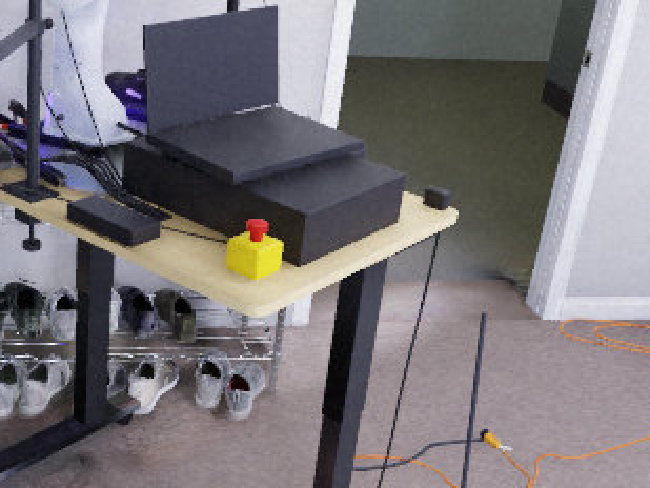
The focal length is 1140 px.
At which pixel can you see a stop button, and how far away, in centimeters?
(251,247), 200.9 centimeters

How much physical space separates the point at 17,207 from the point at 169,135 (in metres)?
0.339

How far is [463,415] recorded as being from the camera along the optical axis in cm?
351.3

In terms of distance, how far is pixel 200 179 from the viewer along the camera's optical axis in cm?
217.7

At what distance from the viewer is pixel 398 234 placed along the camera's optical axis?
7.533 feet

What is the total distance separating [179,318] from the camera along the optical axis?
3.354m

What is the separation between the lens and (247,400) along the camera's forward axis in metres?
3.294

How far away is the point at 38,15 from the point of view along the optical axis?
6.903 feet

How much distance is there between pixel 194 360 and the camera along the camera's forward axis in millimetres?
3577

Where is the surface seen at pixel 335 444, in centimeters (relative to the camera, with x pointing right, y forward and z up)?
(2.0, 250.8, -43.9)

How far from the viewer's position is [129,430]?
3171mm

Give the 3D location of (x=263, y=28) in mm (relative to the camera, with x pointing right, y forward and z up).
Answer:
(-131, 2404, 450)

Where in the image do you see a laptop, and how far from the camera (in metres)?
(282, 139), 2.289 metres
